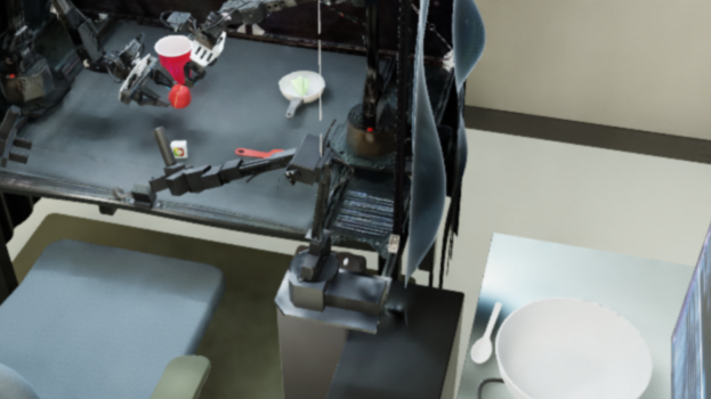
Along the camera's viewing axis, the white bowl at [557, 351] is 1.7 meters out.
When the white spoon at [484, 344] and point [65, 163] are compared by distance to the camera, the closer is the white spoon at [484, 344].
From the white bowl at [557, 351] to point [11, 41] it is 1.6 meters.
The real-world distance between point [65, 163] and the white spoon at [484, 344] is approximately 1.2 meters.
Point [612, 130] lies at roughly 3.7 meters from the camera.
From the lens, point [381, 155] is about 2.4 meters away.
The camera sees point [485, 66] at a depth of 3.6 meters.
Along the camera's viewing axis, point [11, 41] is 2.5 meters out.
